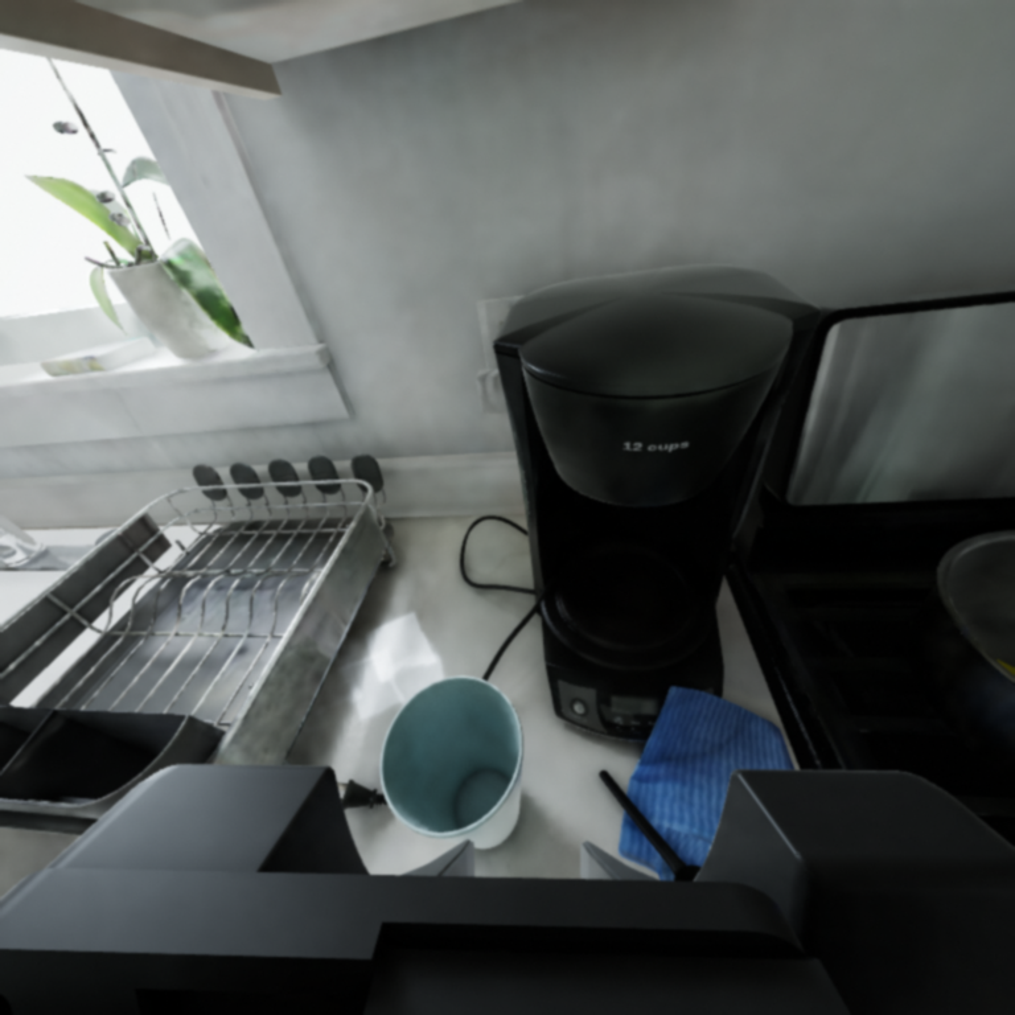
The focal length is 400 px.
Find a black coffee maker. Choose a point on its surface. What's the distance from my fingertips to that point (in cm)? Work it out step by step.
Where the fingertips would meet: pixel (527, 854), depth ≈ 12.4 cm
Black coffee maker: pixel (636, 558), depth ≈ 44.2 cm
Ahead = object depth - fingertip depth = 44.2 - 12.4 = 31.8 cm
Right of the fingertips ≈ 13.5 cm
Down from the fingertips ≈ -5.1 cm
Straight-line distance = √(ahead² + right² + down²) = √(31.8² + 13.5² + (-5.1)²) = 34.9 cm
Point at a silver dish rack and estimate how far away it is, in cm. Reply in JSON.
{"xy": [303, 579], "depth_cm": 53.8}
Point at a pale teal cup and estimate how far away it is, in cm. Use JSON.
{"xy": [432, 735], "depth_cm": 30.0}
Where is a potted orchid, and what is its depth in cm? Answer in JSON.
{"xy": [189, 294], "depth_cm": 45.2}
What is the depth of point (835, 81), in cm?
31.6
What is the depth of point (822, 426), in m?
0.344
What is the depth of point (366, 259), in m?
0.434
